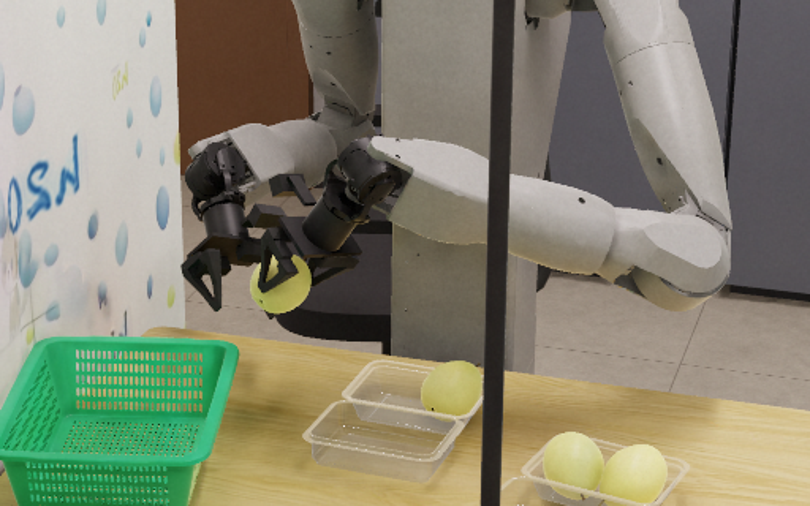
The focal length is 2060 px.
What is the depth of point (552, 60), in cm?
301.2
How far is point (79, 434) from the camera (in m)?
2.684
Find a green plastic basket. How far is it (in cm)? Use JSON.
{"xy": [45, 408], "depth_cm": 265.3}
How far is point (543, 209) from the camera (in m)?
2.568
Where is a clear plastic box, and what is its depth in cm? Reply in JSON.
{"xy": [369, 445], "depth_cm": 267.1}
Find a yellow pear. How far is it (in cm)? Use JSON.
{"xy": [567, 451], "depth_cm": 251.2}
